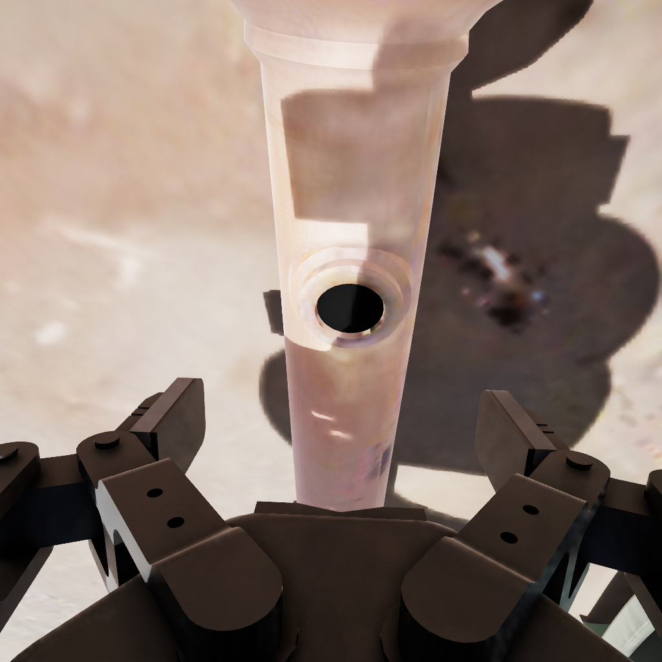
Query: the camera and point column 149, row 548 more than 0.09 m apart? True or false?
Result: false
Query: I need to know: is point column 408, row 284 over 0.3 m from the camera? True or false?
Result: false
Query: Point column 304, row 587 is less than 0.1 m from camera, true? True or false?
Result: true
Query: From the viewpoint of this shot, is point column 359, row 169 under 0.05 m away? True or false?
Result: false
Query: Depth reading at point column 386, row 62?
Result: 0.084 m
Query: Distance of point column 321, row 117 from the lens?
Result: 0.094 m
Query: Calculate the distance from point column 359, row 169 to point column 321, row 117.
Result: 0.013 m
